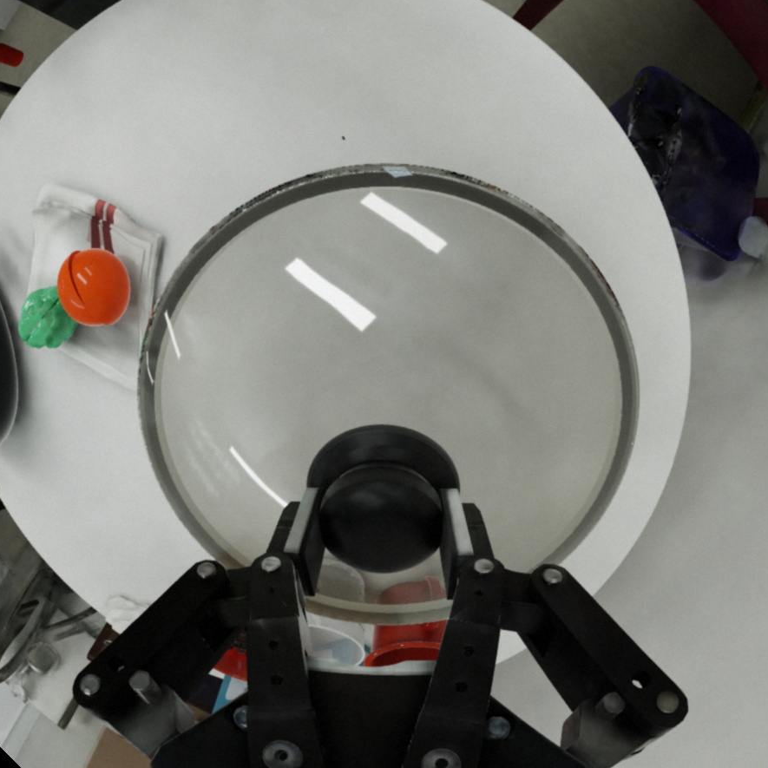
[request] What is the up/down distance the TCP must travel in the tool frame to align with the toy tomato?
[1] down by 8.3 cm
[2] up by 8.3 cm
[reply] 2
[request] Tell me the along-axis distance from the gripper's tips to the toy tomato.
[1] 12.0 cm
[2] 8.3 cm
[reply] 2
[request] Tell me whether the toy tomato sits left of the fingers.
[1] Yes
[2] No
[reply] 1
